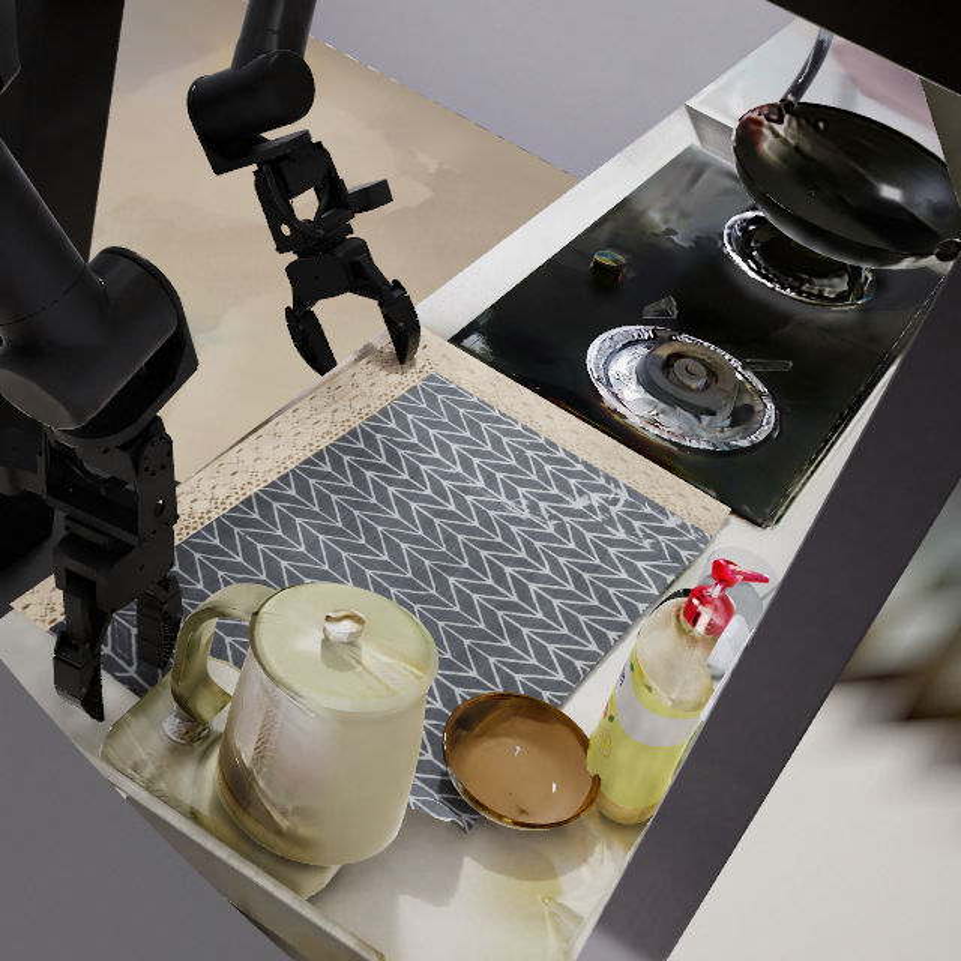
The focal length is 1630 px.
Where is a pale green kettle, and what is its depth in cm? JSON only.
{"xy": [322, 704], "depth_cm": 113.6}
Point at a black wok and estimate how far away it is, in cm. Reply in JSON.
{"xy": [895, 191], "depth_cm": 222.9}
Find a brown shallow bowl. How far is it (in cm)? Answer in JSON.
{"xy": [514, 799], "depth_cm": 137.6}
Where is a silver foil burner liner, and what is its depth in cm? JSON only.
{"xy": [756, 222], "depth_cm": 223.9}
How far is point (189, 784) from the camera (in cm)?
126.9
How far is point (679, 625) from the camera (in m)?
1.297
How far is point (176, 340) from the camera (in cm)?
118.1
